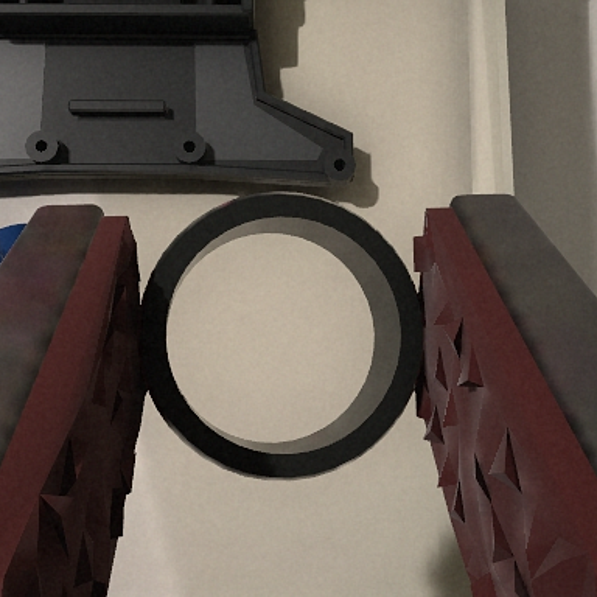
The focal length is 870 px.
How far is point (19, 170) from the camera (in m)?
0.142
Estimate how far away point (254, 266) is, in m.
0.147
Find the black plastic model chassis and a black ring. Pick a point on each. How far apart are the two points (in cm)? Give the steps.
Black plastic model chassis: at (39, 86), depth ≈ 14.5 cm
Black ring: at (244, 213), depth ≈ 6.7 cm
Gap across the image ≈ 4.7 cm
Depth gap = 14.5 - 6.7 = 7.8 cm
Total distance = √(gap across the image² + depth gap²) = √(4.7² + 7.8²) = 9.1 cm
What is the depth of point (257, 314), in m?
0.146
